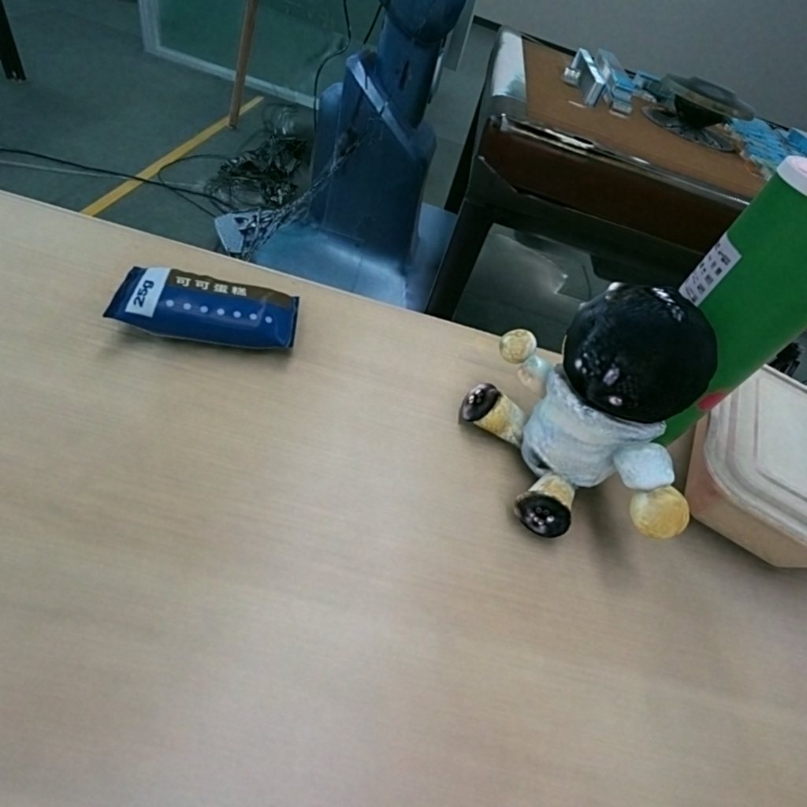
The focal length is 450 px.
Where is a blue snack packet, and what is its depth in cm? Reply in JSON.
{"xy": [196, 299], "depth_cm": 30.4}
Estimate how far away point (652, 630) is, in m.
0.266
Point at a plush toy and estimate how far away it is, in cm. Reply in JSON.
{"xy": [661, 340], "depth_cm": 22.4}
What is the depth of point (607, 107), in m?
1.009
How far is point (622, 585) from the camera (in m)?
0.281
